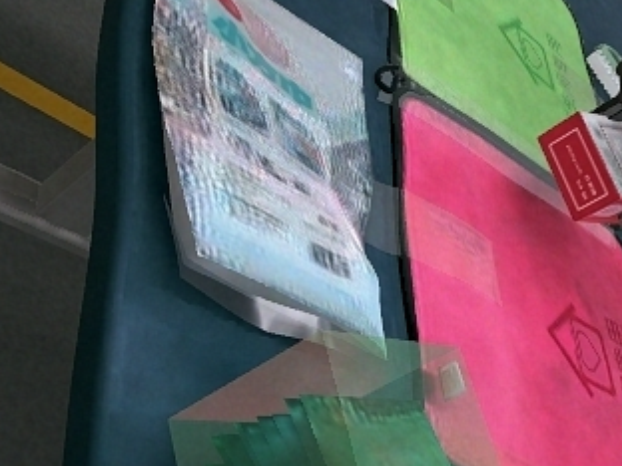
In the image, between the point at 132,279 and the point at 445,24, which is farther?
the point at 445,24

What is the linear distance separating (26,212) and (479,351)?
0.867m

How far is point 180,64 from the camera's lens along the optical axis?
0.573m

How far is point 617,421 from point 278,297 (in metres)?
0.335

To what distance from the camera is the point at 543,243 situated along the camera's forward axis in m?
0.799

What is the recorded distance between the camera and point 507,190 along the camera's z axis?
0.794 meters

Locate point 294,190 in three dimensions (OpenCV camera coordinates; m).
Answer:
(-0.009, -0.023, 0.583)

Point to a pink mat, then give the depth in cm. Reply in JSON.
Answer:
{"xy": [547, 337], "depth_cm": 73.8}

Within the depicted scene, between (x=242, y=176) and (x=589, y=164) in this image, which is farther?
(x=589, y=164)

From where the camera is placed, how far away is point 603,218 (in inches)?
30.09

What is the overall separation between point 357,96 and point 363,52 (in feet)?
0.164

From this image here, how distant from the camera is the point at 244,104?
1.965 ft

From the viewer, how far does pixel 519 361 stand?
69.7 cm

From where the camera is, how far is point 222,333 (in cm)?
52.0

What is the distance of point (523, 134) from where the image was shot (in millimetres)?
860

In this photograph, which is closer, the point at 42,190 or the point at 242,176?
the point at 242,176

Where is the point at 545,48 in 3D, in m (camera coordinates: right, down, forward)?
(0.210, -0.166, 0.988)

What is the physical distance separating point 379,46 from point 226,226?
0.295 m
